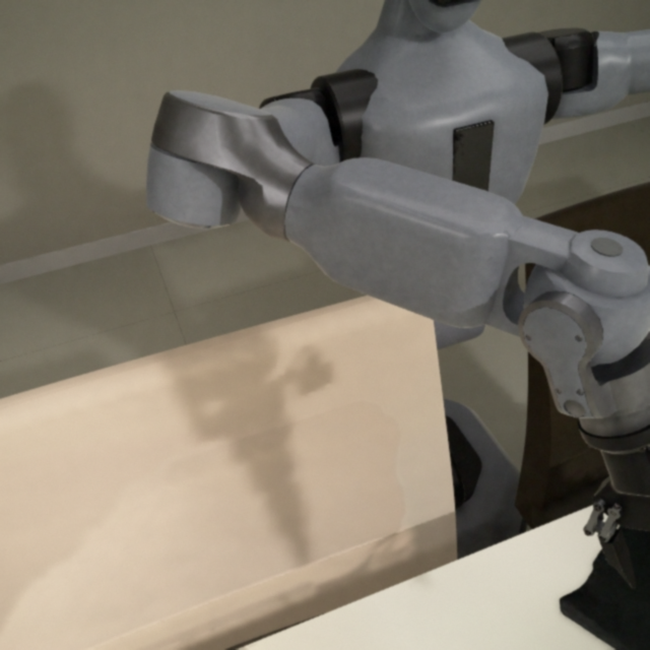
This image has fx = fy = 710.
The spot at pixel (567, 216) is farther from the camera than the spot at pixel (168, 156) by 52cm.
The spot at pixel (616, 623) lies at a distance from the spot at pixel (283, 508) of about 47cm.
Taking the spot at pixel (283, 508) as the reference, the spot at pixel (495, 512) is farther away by 48cm.
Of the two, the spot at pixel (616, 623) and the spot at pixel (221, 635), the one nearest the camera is the spot at pixel (616, 623).
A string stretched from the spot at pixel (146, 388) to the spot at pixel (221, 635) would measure 47cm.
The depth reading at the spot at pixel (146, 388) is 92cm.
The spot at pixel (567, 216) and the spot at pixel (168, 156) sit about 74cm from each other.
